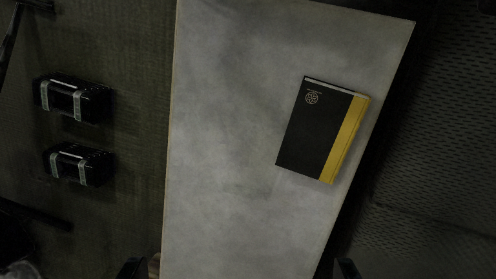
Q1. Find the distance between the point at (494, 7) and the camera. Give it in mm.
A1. Approximately 180 mm.

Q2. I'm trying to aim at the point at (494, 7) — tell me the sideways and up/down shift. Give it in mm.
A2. Right: 152 mm; up: 124 mm.

